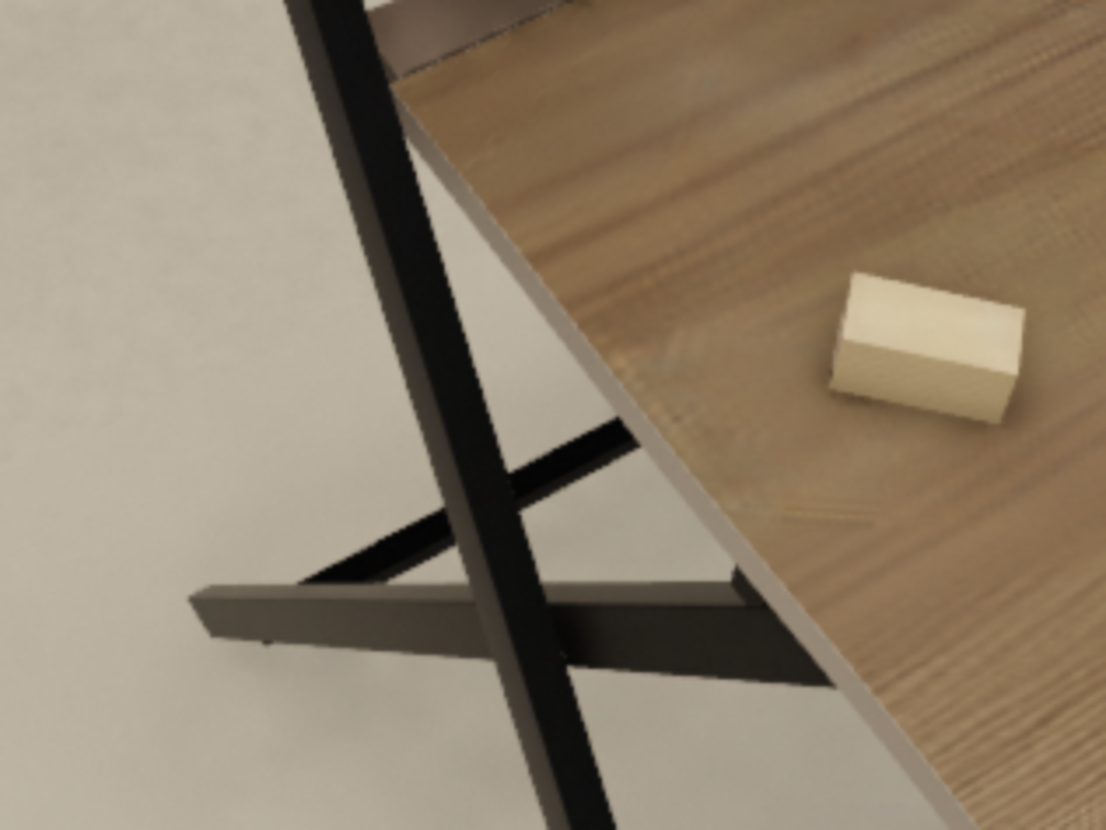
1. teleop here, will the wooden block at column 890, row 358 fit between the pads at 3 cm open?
no
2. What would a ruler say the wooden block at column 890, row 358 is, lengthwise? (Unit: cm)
Approximately 6.2 cm.
